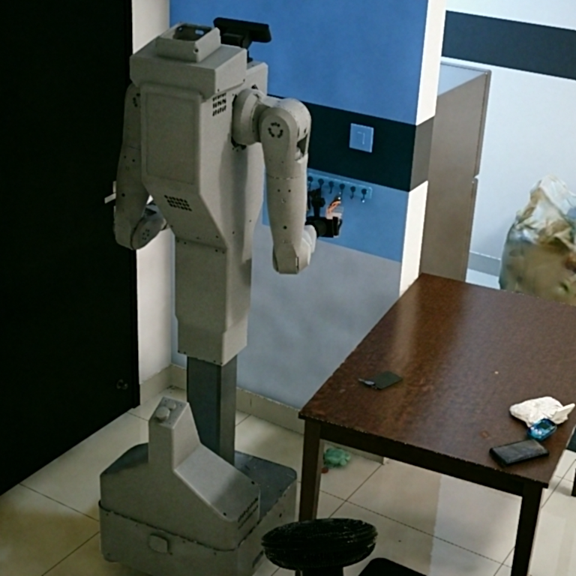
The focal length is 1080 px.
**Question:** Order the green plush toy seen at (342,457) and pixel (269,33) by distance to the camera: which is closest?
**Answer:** Pixel (269,33), by the look of it.

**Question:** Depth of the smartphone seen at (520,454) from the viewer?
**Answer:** That's 2.89 metres.

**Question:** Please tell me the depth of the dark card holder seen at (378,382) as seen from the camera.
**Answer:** About 3.22 metres.

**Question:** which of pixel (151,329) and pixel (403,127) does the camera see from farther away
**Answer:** Pixel (151,329) is farther.

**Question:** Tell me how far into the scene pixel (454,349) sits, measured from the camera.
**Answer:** Roughly 3.45 metres.

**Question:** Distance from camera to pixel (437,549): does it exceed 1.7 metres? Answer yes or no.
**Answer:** yes

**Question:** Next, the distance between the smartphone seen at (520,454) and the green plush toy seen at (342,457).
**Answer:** roughly 1.31 metres

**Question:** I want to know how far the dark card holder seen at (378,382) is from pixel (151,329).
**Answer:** It's about 1.43 metres.

